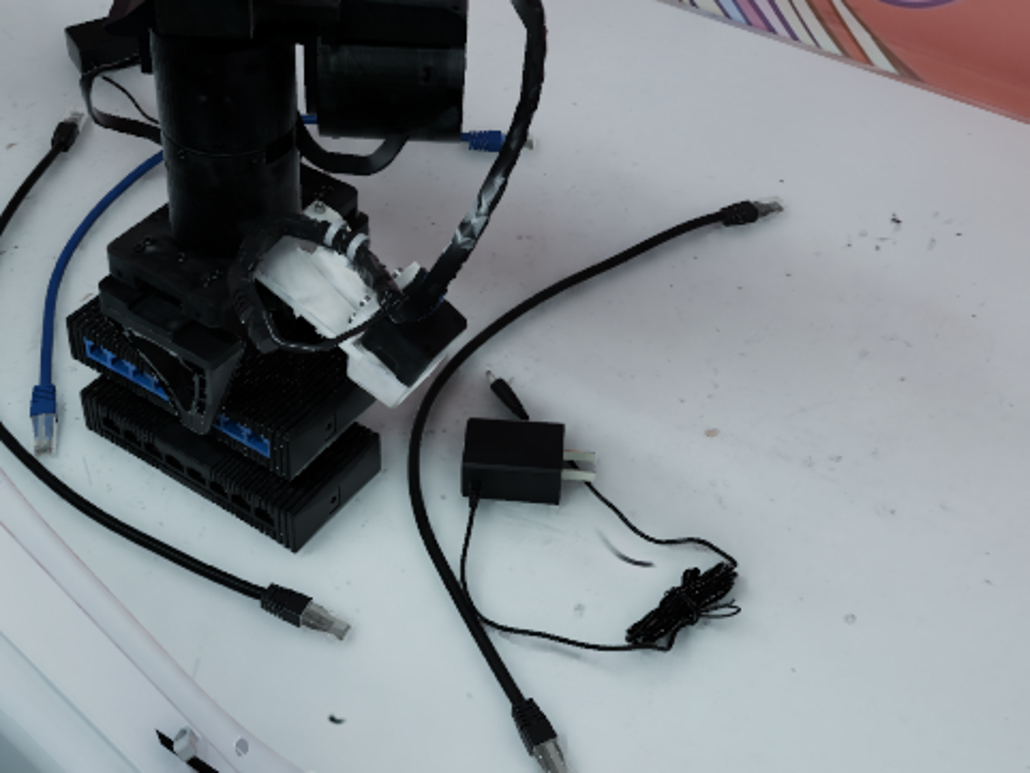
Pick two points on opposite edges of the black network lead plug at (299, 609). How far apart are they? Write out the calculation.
True size ≈ 4.4 cm
Edge pixels: (263, 594), (350, 632)
Size in pixels = sqrt((350 - 263)^2 + (632 - 594)^2) = 95 px
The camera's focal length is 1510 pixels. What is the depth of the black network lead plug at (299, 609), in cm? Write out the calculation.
Depth = focal length * true size / size in pixels = 1510 * 4.4 / 95 = 69.9 cm
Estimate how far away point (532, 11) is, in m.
0.592
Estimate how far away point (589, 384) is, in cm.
80.7
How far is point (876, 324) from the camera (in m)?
0.849
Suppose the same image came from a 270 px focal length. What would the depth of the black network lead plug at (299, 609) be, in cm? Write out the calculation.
Depth = focal length * true size / size in pixels = 270 * 4.4 / 95 = 12.5 cm
